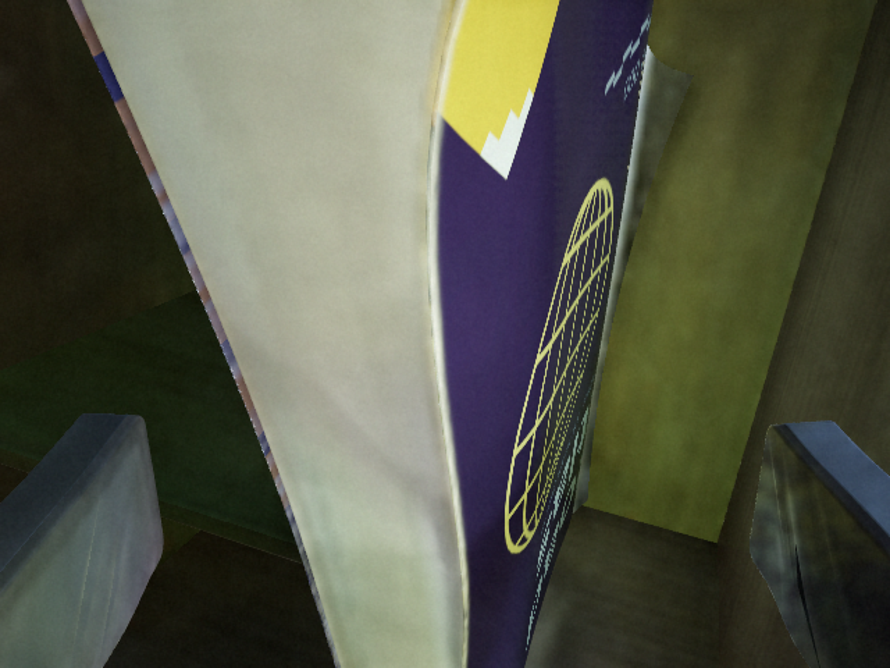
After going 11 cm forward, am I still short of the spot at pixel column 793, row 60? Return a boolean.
True
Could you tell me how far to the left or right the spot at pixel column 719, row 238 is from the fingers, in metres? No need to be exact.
0.12 m right.
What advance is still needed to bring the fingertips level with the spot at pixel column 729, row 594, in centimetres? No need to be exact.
17 cm.
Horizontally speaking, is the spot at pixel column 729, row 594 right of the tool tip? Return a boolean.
True
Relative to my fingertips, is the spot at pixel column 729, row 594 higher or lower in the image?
Lower.
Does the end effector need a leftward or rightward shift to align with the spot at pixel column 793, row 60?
Right.
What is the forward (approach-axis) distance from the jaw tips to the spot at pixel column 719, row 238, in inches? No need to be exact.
10 in.
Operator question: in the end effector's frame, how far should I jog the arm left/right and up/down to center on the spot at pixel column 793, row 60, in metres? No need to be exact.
0.14 m right, 0.05 m up.
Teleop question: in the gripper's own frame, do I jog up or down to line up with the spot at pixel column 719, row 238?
Down.
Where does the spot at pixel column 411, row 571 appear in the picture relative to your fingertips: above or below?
Below.
